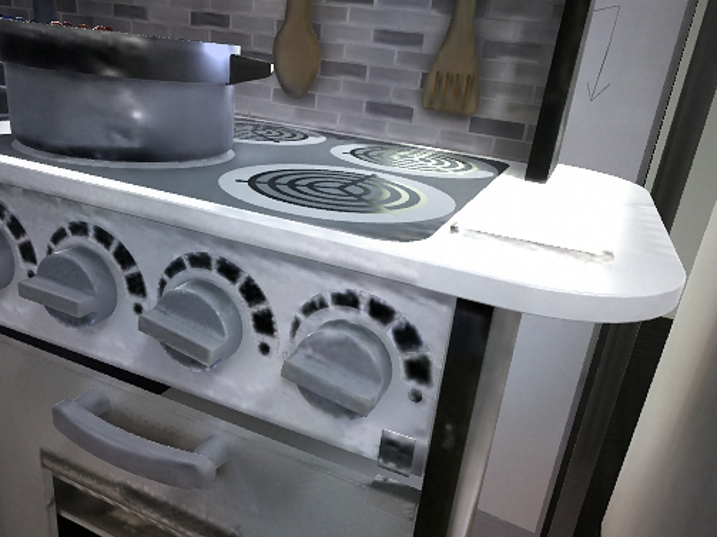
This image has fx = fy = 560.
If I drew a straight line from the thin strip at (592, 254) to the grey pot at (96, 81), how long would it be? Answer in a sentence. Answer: The grey pot at (96, 81) lies at a distance from the thin strip at (592, 254) of about 9.1 in.
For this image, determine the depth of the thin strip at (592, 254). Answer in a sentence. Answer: Looking through the camera, the thin strip at (592, 254) is about 8.2 in away.
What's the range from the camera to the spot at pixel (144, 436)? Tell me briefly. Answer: The depth of the spot at pixel (144, 436) is 12.0 in.
